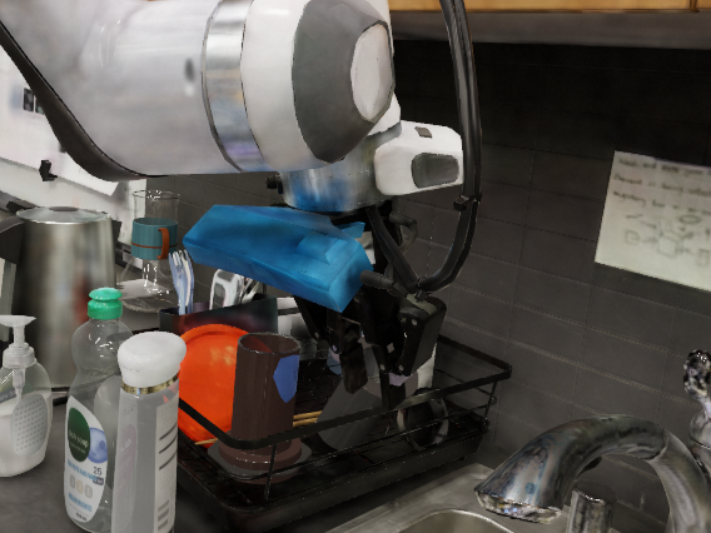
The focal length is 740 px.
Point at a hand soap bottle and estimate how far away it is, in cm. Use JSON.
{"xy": [15, 404], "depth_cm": 77.1}
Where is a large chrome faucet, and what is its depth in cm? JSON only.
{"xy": [710, 492], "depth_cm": 64.1}
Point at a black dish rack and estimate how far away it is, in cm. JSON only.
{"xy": [235, 442], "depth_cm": 64.7}
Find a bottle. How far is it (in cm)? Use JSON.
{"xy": [140, 433], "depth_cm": 58.7}
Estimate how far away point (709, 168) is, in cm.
75.6
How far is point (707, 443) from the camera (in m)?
0.64
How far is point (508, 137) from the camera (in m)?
0.92
